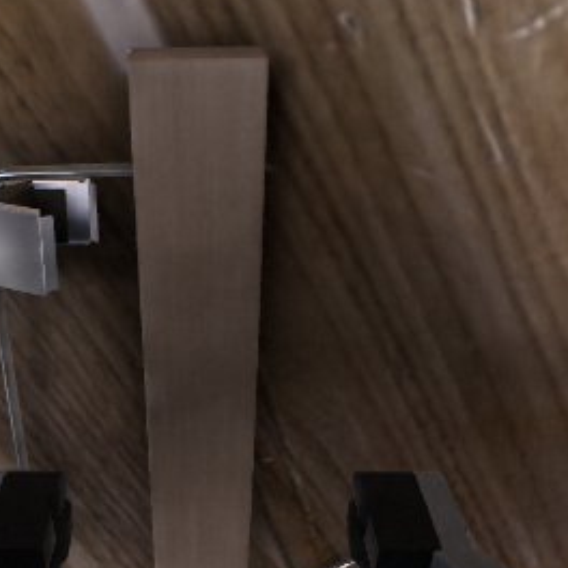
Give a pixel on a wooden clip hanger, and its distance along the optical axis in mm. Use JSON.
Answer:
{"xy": [205, 446], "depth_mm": 176}

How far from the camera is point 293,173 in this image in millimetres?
151

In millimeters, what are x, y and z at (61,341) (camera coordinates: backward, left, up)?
(-169, 60, -15)

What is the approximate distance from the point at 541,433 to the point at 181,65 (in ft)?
0.494

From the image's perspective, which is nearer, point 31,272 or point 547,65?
point 31,272

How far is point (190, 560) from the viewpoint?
0.199m

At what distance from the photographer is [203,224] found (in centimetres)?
14.1

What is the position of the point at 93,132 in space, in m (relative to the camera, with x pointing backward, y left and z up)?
(-0.141, 0.043, 0.034)

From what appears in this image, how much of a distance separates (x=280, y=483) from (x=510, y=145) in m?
0.118

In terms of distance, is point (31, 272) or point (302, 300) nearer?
point (31, 272)

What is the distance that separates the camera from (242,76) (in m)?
0.126

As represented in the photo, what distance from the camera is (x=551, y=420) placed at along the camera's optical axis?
0.660 ft

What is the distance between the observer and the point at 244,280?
15.0 cm

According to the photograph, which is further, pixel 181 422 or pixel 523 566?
pixel 523 566

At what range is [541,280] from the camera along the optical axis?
174mm

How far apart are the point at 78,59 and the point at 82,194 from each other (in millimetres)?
30

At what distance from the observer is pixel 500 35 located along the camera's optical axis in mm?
140

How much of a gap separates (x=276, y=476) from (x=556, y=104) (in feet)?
0.421
